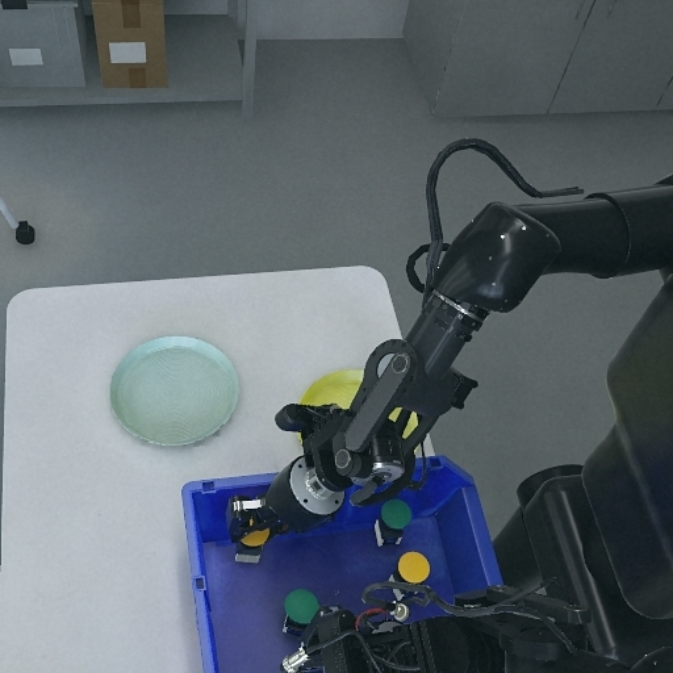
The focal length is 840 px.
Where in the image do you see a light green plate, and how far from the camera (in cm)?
(163,400), 125.0 cm

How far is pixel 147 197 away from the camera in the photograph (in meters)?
2.448

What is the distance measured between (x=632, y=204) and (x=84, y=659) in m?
0.830

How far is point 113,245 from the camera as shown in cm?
233.5

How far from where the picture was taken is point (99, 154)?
8.276ft

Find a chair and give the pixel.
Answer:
[21, 230]

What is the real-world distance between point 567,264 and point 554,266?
1.6 cm

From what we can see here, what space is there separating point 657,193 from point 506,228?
0.197m

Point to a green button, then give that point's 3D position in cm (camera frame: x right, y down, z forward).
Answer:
(389, 521), at (6.9, 23.9, 108.6)

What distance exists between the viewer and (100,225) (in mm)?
2369

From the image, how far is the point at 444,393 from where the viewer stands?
844mm

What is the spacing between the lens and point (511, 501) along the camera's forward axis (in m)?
2.039

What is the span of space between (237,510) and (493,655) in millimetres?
347

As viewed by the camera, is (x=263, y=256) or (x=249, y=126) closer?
(x=263, y=256)

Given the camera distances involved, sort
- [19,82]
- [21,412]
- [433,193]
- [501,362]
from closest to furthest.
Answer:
[433,193] < [21,412] < [501,362] < [19,82]

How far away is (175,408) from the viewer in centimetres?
124.5

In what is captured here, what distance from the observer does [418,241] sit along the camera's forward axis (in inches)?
97.70

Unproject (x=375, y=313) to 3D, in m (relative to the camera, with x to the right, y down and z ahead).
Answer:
(0.064, -0.038, 1.393)

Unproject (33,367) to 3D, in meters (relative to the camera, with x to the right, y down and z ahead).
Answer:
(-0.454, 0.046, 1.258)

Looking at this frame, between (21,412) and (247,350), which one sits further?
(247,350)
